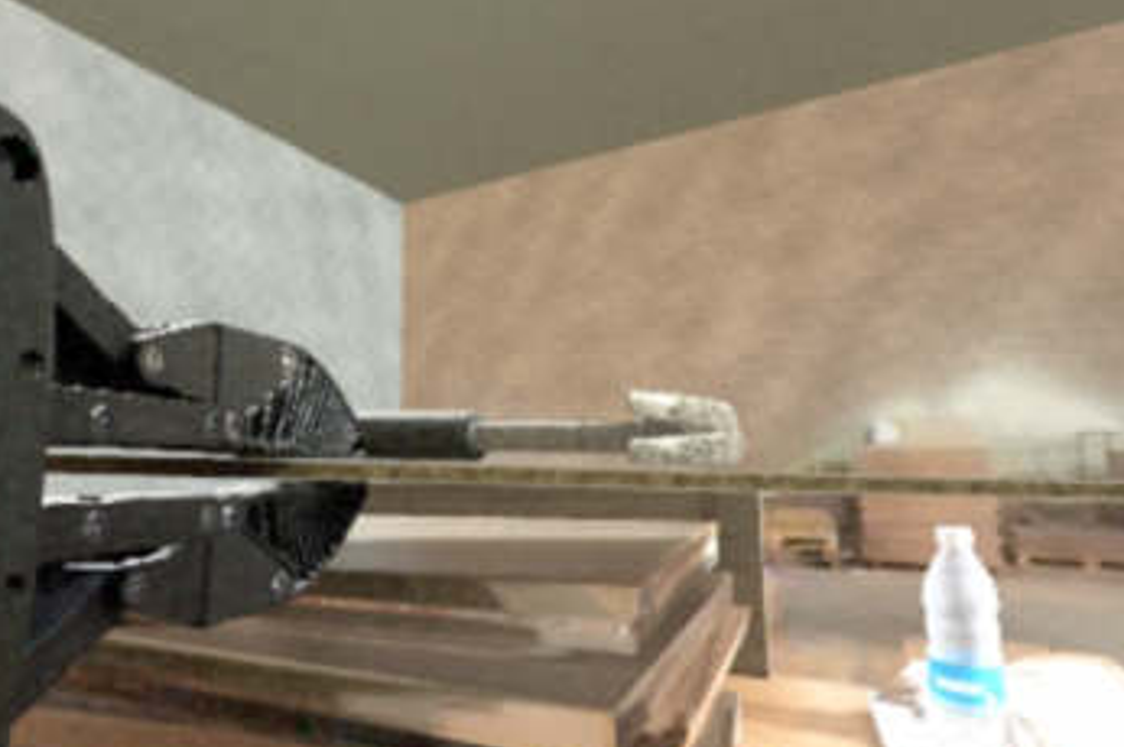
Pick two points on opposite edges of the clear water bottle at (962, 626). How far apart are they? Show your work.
Real size ≈ 16.0 cm
Edge pixels: (956, 546), (970, 717)
Size in pixels = √((970 - 956)² + (717 - 546)²) = 172 px
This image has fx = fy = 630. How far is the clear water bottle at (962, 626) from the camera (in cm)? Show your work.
Depth = focal length × real size / size in pixels = 630 × 16.0 / 172 = 58.6 cm
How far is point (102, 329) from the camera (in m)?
0.101
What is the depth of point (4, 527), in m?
0.067
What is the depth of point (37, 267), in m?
0.072
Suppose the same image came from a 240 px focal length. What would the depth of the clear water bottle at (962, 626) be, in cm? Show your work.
Depth = focal length × real size / size in pixels = 240 × 16.0 / 172 = 22.3 cm
